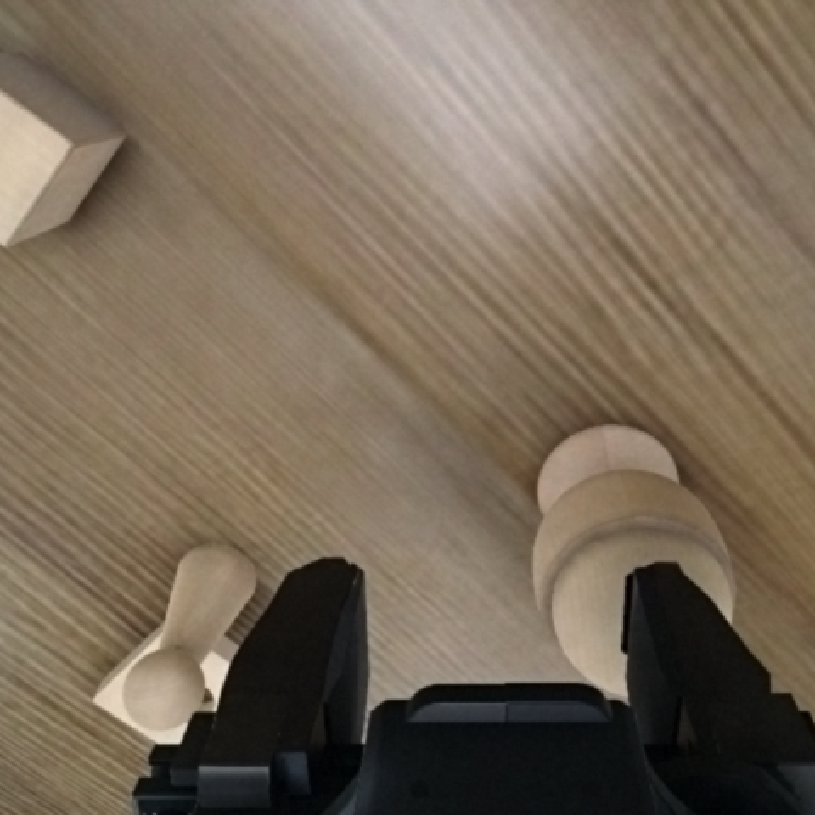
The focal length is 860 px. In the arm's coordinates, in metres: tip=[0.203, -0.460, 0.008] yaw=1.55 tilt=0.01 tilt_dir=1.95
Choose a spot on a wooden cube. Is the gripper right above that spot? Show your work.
Wooden cube: at (9, 114)
Where the gripper would land: (490, 413)
Error right in the image ~ -0.105 m
Error up in the image ~ 0.085 m
Image right, in the arm's axes = (cos(yaw), sin(yaw)) = (cos(1.55), sin(1.55)) = (0.021, 1.000)
Image up, in the arm's axes = (-sin(yaw), cos(yaw)) = (-1.000, 0.021)
Move = error right * image right + error up * image up = -0.105 * (0.021, 1.000) + 0.085 * (-1.000, 0.021) = (-0.087, -0.103) m
Goal = tip + move = (0.203, -0.460) + (-0.087, -0.103) = (0.116, -0.563) m
Distance to move = sqrt((-0.087)**2 + (-0.103)**2) = 0.135 m
Lined up (within 0.02 m)? 0.135 >= 0.02, so no
